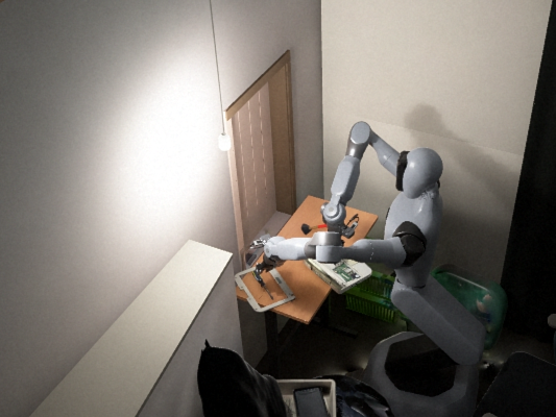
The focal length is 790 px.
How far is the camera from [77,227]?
2.45 meters

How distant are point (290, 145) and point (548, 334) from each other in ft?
5.50

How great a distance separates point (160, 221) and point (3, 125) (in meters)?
0.92

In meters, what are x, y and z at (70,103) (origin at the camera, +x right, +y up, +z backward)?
(-0.599, 0.303, -2.260)

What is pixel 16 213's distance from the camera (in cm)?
217.9

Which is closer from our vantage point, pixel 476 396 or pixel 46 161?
pixel 46 161

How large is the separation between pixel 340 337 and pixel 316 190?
0.80 meters

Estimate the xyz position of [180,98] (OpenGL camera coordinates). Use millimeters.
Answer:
(-343, 389, -2778)

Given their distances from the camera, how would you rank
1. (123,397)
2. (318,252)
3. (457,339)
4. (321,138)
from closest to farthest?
(123,397)
(318,252)
(457,339)
(321,138)

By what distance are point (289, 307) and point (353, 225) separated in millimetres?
438

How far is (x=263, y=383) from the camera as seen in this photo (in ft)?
10.27

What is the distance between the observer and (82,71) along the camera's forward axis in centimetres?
227.1

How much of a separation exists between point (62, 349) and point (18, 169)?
0.70 meters

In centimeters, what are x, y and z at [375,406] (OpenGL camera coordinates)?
(41.3, -84.2, -336.6)

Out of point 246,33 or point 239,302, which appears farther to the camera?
point 239,302

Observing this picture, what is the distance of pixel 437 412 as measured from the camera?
352.8 centimetres

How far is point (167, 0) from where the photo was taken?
2.55m

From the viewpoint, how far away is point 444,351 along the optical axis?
3.47 metres

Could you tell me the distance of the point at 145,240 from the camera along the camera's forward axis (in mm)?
2821

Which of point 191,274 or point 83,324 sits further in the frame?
point 191,274

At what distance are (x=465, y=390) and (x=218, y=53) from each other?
1.89m

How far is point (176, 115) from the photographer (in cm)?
278.3

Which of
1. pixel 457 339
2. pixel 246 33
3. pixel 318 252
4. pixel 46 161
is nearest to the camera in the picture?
pixel 46 161
